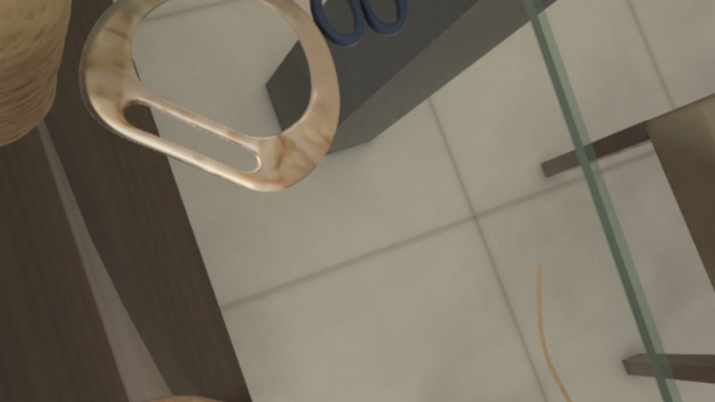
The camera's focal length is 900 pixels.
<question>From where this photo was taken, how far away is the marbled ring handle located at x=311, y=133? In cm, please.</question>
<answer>Roughly 58.8cm</answer>
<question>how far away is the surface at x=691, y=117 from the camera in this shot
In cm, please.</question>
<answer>Roughly 116.3cm</answer>
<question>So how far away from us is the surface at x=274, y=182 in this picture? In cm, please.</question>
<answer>Roughly 57.5cm</answer>
